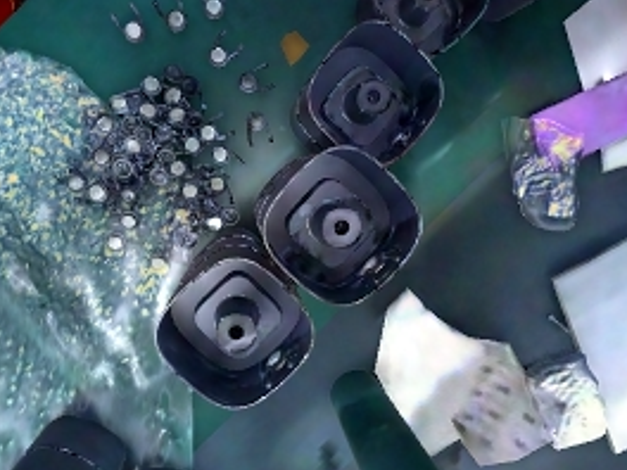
**Please tell me whether the plastic housing near x=385, y=207 or the point at x=269, y=155 is farther from the camera. Tell me briefly.**
The more distant is the point at x=269, y=155.

**Not the pixel distance, the real one: how far is the point at x=252, y=119 from the point at x=148, y=248? Tell me briefly.**
About 143 mm.

**Compare the depth of the point at x=153, y=290 and the point at x=459, y=418. Which is farther? Tell me briefly.**
The point at x=459, y=418 is further.

